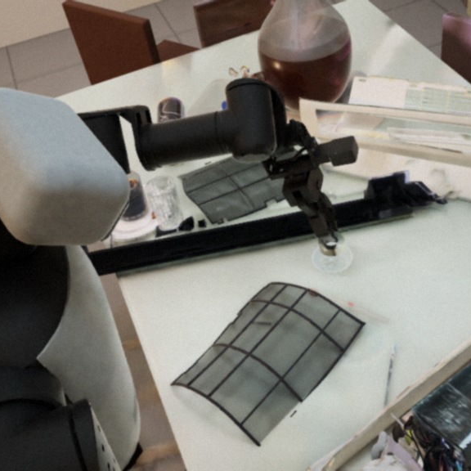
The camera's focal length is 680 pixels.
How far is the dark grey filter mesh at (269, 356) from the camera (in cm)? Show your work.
Physical span ≈ 29.1 cm
Edge pixels: (220, 409), (326, 297)
Span in the image = sqrt((326 - 220)^2 + (409 - 297)^2) = 154 px
Depth = focal length * physical span / span in the image = 680 * 29.1 / 154 = 128.5 cm
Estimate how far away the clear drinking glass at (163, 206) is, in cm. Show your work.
Physical span ≈ 6.1 cm
Edge pixels: (153, 210), (179, 201)
Span in the image = sqrt((179 - 153)^2 + (210 - 201)^2) = 28 px
Depth = focal length * physical span / span in the image = 680 * 6.1 / 28 = 148.1 cm
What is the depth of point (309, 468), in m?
1.04
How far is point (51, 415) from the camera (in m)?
0.56
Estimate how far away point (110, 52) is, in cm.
236.4
